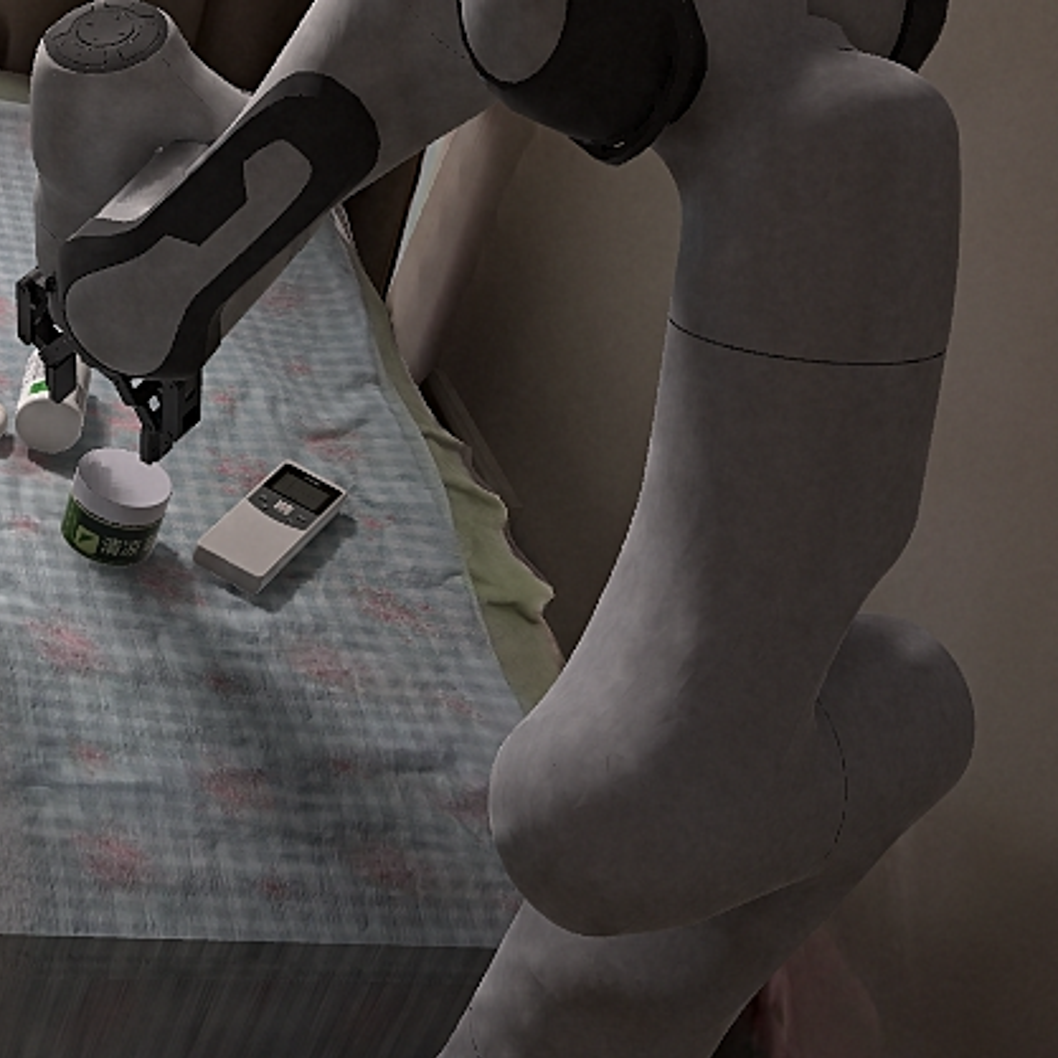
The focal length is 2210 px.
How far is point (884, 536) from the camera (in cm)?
87.5
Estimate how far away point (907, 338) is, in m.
0.843
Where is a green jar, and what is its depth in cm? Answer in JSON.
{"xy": [97, 534], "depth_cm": 150.4}
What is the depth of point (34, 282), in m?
1.426
